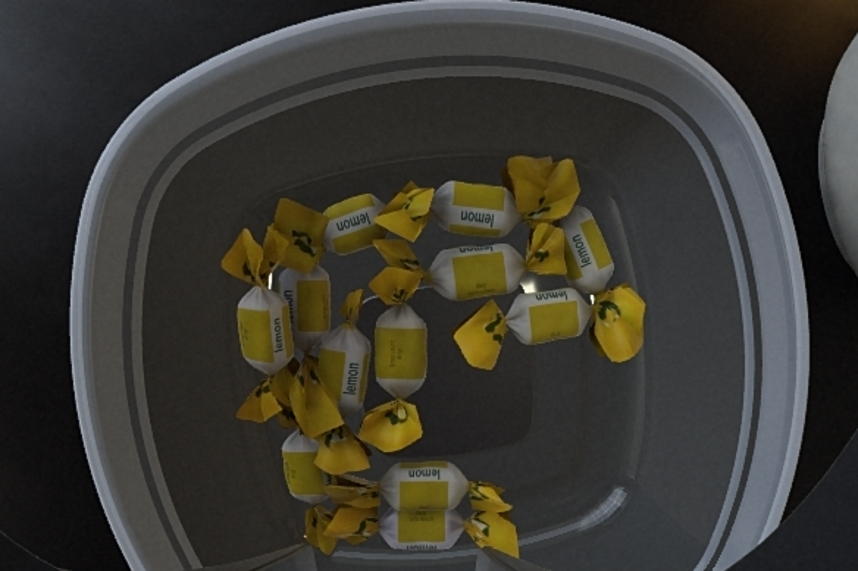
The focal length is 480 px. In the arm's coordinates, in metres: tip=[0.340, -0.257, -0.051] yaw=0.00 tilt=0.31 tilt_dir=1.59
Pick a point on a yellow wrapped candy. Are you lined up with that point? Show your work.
Yellow wrapped candy: pixel (345, 526)
Spot straight below the gripper: (398, 509)
Gap right in the image ≈ -0.016 m
Gap up in the image ≈ -0.004 m
Image right, in the arm's axes = (cos(yaw), sin(yaw)) = (cos(0.00), sin(0.00)) = (1.000, 0.000)
Image up, in the arm's axes = (-sin(yaw), cos(yaw)) = (0.000, 1.000)
Move = gap right * image right + gap up * image up = -0.016 * (1.000, 0.000) + (-0.004) * (0.000, 1.000) = (-0.016, -0.004) m
Goal = tip + move = (0.340, -0.257) + (-0.016, -0.004) = (0.324, -0.261) m
Length of the move = sqrt((-0.016)^2 + (-0.004)^2) = 0.016 m
Lined up (within 0.02 m)? 0.016 < 0.02, so yes
